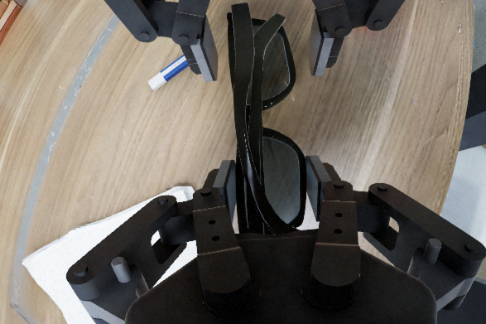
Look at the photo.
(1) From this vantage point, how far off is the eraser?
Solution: Its depth is about 0.271 meters.
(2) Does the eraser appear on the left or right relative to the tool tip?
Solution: Confirmed: left.
